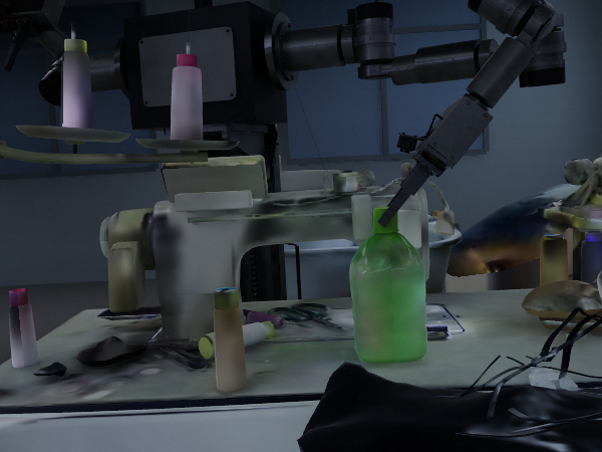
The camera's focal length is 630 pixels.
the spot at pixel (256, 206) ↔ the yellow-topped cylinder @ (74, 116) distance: 32.2 cm.
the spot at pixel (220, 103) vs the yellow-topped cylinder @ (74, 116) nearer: The yellow-topped cylinder @ (74, 116).
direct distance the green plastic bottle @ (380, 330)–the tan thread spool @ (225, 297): 21.4 cm.
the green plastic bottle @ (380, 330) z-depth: 81.8 cm.
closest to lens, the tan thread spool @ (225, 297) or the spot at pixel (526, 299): The tan thread spool @ (225, 297).
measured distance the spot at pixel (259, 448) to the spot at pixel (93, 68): 101.0 cm.
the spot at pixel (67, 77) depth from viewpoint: 75.2 cm.
